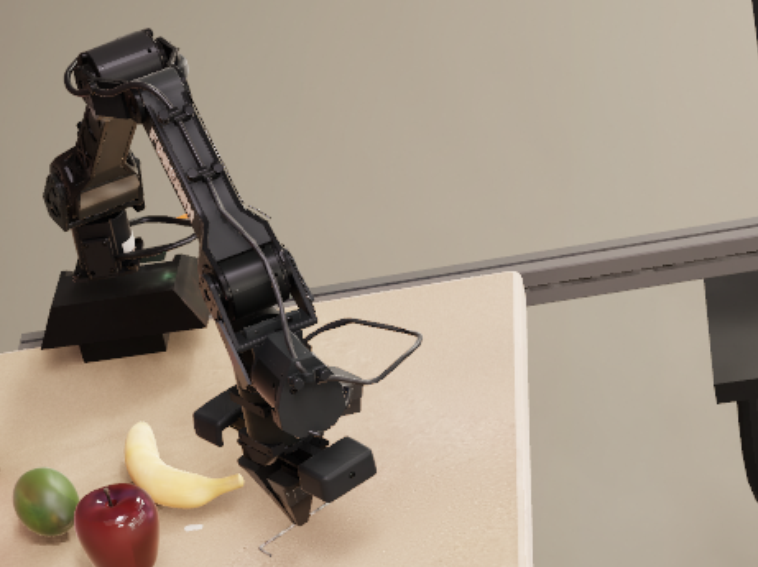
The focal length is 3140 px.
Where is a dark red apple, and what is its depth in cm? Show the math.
Position in the image: (117, 510)
Endpoints: (76, 533), (159, 533)
Apparent size = 159 - 76 = 83 px
Physical size ≈ 7.3 cm
Distance = focal length · physical size / apparent size = 3140 · 7.3 / 83 = 276.2 cm
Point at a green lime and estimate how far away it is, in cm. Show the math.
Position in the image: (45, 492)
Endpoints: (36, 533), (53, 468)
Apparent size = √((53 - 36)² + (533 - 468)²) = 67 px
Physical size ≈ 6.3 cm
Distance = focal length · physical size / apparent size = 3140 · 6.3 / 67 = 295.3 cm
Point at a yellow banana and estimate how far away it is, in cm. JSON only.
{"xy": [191, 485], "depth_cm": 284.2}
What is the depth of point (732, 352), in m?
3.394
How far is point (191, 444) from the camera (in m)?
2.960
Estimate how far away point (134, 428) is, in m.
2.946
